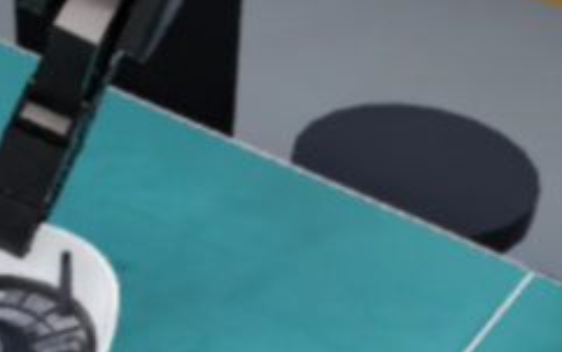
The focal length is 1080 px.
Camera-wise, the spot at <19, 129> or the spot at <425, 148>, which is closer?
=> spot at <19, 129>
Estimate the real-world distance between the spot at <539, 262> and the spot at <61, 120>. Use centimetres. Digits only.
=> 157
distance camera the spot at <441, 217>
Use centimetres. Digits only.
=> 119
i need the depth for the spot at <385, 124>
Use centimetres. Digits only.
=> 135
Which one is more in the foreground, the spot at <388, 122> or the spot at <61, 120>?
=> spot at <61, 120>
